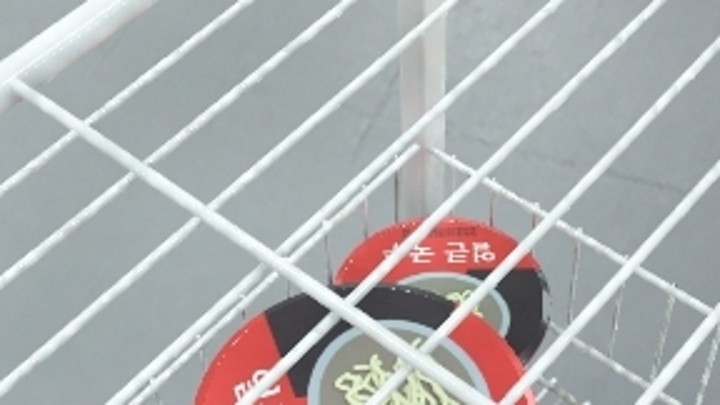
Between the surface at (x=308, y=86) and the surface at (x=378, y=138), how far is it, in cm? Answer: 10.4
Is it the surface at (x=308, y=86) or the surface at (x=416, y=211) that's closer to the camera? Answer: surface at (x=416, y=211)
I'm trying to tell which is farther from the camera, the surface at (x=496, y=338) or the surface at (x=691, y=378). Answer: surface at (x=691, y=378)
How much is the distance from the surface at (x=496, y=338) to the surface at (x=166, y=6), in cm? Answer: 98.4
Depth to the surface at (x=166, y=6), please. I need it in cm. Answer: 136.9
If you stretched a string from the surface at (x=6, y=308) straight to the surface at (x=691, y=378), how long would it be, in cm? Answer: 59.9
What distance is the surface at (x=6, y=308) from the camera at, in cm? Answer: 110.8
